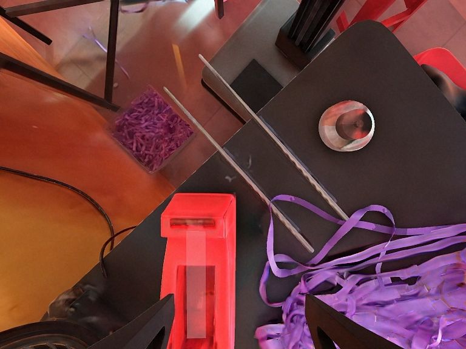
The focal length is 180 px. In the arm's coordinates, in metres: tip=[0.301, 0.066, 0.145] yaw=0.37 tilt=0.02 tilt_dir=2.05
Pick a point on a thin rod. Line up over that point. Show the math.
Thin rod: pixel (247, 176)
Going straight down, the gripper lands at: (236, 236)
Error right in the picture ≈ 0.010 m
Error up in the picture ≈ 0.066 m
Picture right, in the arm's axes = (cos(yaw), sin(yaw)) = (cos(0.37), sin(0.37)) = (0.932, 0.362)
Picture up, in the arm's axes = (-sin(yaw), cos(yaw)) = (-0.362, 0.932)
Move = error right * picture right + error up * picture up = 0.010 * (0.932, 0.362) + 0.066 * (-0.362, 0.932) = (-0.015, 0.065) m
Target = tip + move = (0.301, 0.066) + (-0.015, 0.065) = (0.286, 0.131) m
Distance to move = sqrt((-0.015)^2 + 0.065^2) = 0.067 m
Lined up before moving (within 0.02 m)? 0.067 >= 0.02, so no
